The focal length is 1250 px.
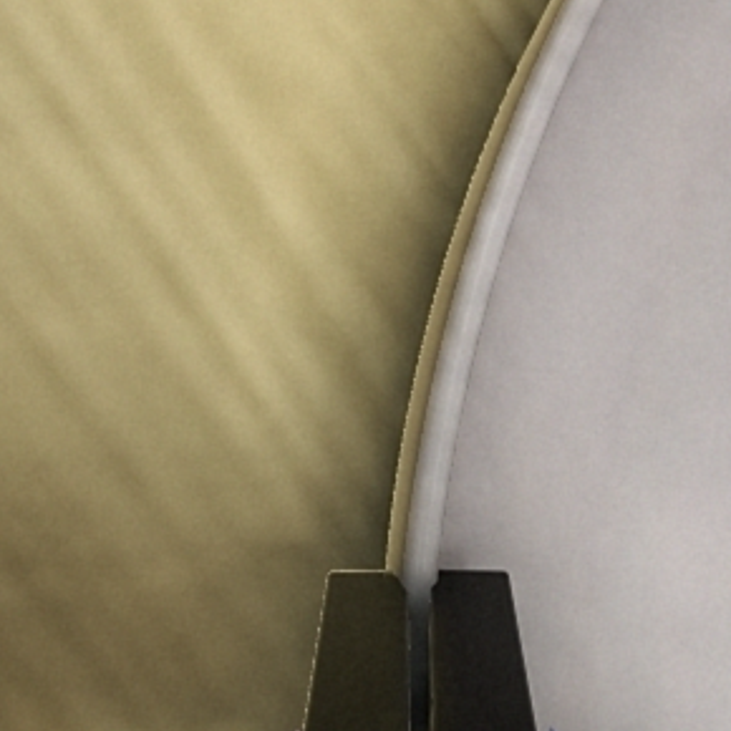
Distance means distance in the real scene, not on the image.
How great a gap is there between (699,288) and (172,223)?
5.4 centimetres

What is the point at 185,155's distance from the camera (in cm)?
12.0

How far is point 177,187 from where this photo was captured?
0.119m

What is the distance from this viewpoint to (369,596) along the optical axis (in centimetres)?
10.3

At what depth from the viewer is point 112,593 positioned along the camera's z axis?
0.384 ft

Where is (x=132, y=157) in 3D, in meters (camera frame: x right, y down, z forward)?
(-0.021, -0.019, 0.118)

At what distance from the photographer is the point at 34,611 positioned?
0.115m

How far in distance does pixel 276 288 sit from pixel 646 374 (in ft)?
0.127

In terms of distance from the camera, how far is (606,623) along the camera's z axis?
12.7cm

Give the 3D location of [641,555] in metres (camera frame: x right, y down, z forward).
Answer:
(0.029, 0.020, 0.128)

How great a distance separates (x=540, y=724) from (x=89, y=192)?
0.067 m

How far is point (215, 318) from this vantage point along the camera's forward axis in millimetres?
121

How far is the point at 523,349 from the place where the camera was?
0.388 ft

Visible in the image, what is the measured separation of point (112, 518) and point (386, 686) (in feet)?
0.132

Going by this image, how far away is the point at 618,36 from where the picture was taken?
119 mm

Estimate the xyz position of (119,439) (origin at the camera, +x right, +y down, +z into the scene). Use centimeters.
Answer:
(-2.3, 0.7, 11.7)
